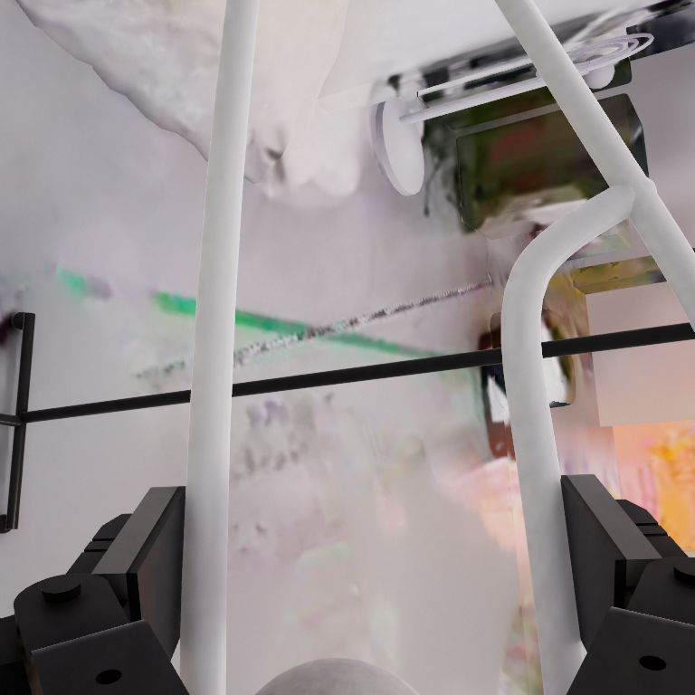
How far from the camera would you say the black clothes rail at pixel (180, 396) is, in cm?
129.7 centimeters
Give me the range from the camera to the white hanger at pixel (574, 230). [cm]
16.0 centimeters
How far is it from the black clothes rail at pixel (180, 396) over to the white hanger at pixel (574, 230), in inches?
46.6 inches
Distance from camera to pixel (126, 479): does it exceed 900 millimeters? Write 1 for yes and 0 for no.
1
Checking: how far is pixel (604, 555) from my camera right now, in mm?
117 millimeters
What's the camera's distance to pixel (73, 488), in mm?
1624 millimeters
